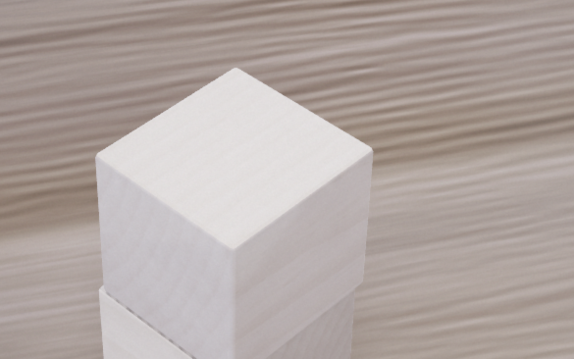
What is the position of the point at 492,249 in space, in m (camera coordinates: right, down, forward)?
(0.045, 0.015, 0.366)

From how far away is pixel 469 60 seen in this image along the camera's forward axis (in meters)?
0.416

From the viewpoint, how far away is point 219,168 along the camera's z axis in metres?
0.249

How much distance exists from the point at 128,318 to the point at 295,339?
2.7cm

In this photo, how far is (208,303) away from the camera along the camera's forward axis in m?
0.248

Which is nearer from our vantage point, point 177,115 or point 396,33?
point 177,115

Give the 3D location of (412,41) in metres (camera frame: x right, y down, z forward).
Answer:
(0.032, -0.035, 0.421)

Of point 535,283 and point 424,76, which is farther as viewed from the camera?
point 424,76

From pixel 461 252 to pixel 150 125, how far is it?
0.414 ft

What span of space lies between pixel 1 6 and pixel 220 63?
6.0 centimetres

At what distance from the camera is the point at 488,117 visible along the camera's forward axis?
0.400 metres

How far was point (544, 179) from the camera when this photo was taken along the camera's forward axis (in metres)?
0.384

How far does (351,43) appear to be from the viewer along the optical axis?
16.53 inches

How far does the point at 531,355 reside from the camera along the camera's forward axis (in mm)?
343

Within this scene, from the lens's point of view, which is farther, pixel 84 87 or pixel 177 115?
pixel 84 87

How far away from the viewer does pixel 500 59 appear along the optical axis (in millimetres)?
417

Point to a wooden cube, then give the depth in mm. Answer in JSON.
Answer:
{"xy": [225, 221], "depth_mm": 240}

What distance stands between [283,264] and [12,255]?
12.7cm
